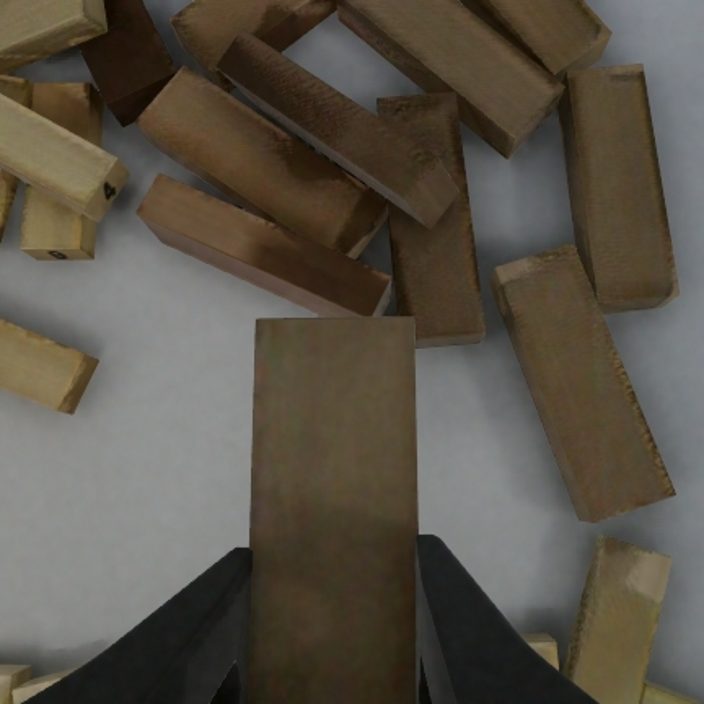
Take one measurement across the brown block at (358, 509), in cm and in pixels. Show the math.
Physical size ≈ 2.2 cm
Opposite edges: (249, 509), (418, 510)
Apparent size = √((418 - 249)² + (510 - 509)²) = 169 px
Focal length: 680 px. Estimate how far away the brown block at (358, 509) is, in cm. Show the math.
Depth = focal length · physical size / apparent size = 680 · 2.2 / 169 = 8.9 cm
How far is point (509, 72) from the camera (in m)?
0.194
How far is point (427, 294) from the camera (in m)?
0.180
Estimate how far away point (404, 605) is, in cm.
8.8
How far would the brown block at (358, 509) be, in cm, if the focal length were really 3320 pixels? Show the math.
Depth = focal length · physical size / apparent size = 3320 · 2.2 / 169 = 43.2 cm
